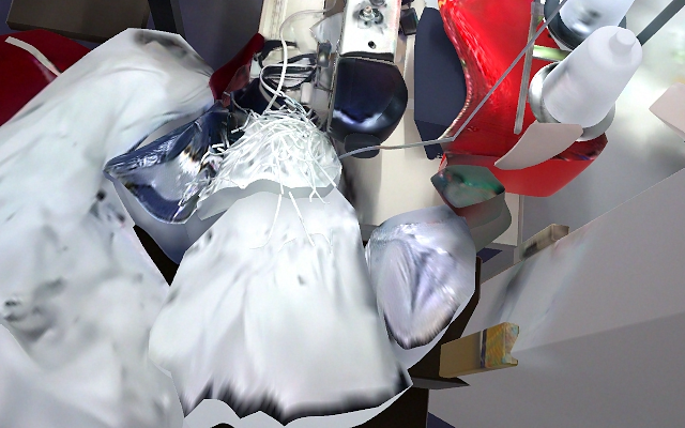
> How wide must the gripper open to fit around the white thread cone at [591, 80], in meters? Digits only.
0.092
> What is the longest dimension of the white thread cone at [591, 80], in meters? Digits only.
0.166
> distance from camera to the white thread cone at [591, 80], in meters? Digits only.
0.913
